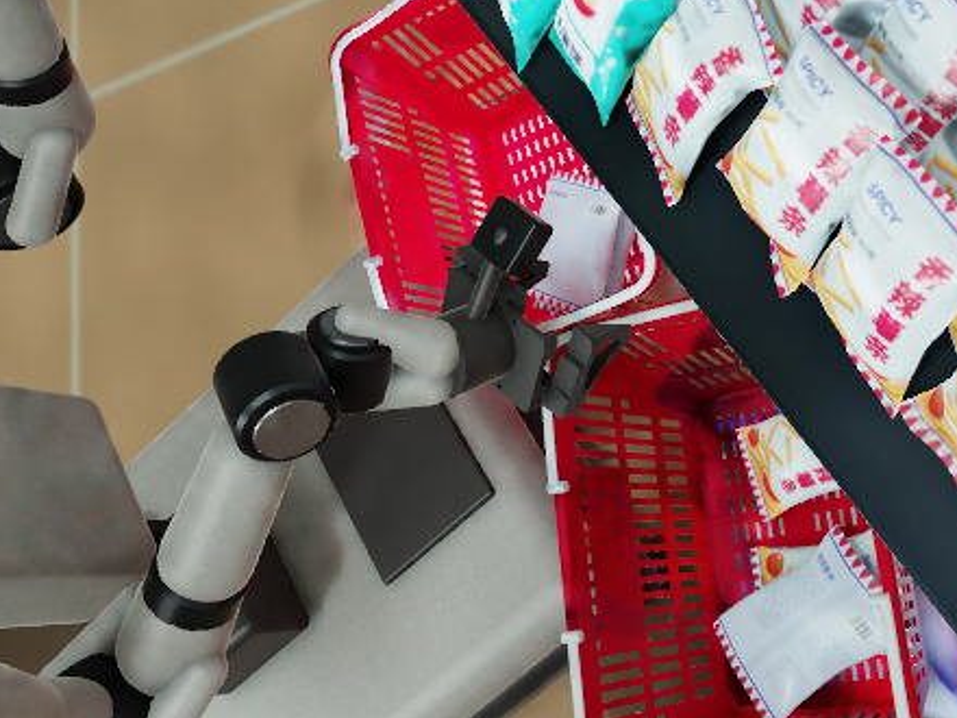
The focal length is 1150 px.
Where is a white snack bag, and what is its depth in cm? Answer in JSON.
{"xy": [764, 625], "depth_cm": 96.4}
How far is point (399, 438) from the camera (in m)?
1.15
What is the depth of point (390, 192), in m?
1.09
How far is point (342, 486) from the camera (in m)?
1.16
